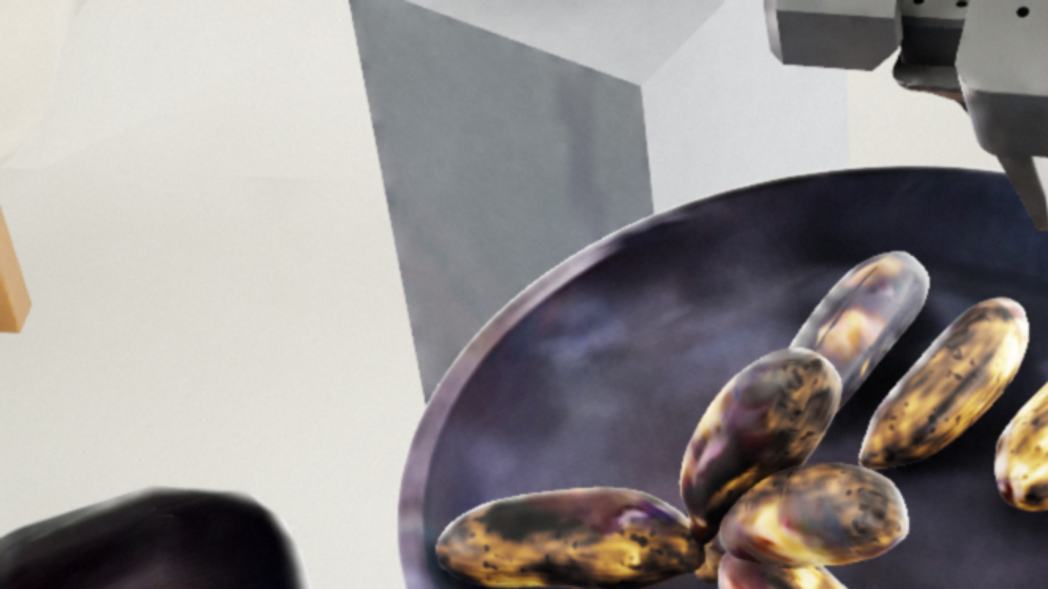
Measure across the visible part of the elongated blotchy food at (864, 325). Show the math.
Actual span ≈ 2.7 cm
Endpoints: (827, 295), (891, 347)
Span in the image = √((891 - 827)² + (347 - 295)²) = 82 px
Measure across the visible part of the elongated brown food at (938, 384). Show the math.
Actual span ≈ 2.6 cm
Endpoints: (915, 363), (977, 418)
Span in the image = √((977 - 915)² + (418 - 363)²) = 83 px
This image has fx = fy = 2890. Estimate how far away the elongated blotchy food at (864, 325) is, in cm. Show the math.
Depth = focal length · actual span / span in the image = 2890 · 2.7 / 82 = 95.2 cm
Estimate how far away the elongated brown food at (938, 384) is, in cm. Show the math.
Depth = focal length · actual span / span in the image = 2890 · 2.6 / 83 = 90.5 cm
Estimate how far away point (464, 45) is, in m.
1.109
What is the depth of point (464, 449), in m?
0.931
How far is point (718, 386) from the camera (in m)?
0.951
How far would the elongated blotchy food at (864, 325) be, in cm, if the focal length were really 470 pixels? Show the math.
Depth = focal length · actual span / span in the image = 470 · 2.7 / 82 = 15.5 cm
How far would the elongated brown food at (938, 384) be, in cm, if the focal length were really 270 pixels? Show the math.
Depth = focal length · actual span / span in the image = 270 · 2.6 / 83 = 8.5 cm
